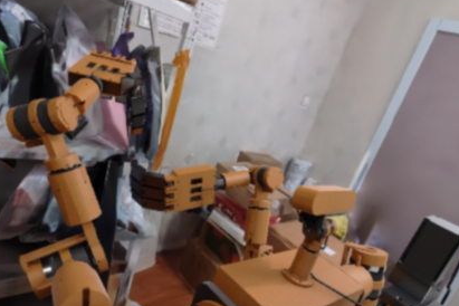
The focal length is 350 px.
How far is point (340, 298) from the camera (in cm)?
67.9
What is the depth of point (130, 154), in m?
1.34
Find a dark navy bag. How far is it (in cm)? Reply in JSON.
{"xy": [147, 150], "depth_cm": 134.4}
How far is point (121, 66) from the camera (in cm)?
84.9
